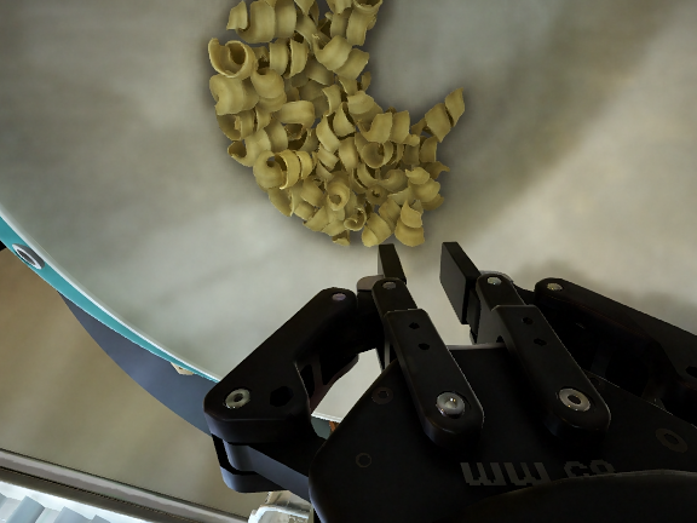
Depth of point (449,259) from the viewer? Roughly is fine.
15 cm
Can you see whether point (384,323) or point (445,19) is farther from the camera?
Point (445,19)
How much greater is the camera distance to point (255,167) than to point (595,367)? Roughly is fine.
11 cm
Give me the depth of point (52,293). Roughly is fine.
97 cm
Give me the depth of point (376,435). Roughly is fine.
7 cm
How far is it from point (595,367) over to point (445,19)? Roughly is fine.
19 cm
